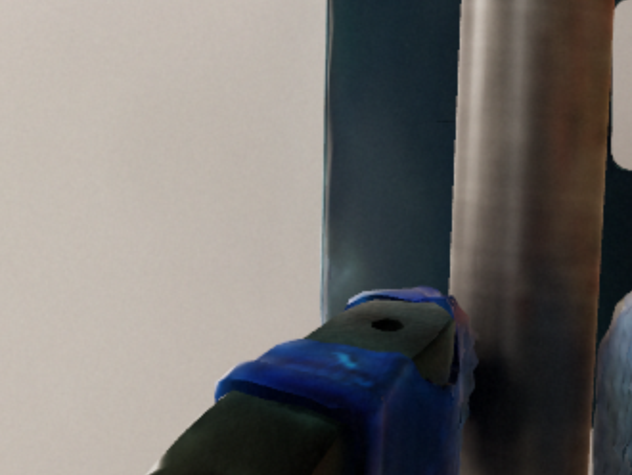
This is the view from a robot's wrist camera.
is the spot at pixel [564, 401] further away than 10 in from cam
Return a boolean. Answer: false
is the spot at pixel [475, 474] further away than 3 in from cam
Return a boolean. Answer: true
is the spot at pixel [571, 150] further away than 2 in from cam
Return a boolean. Answer: true
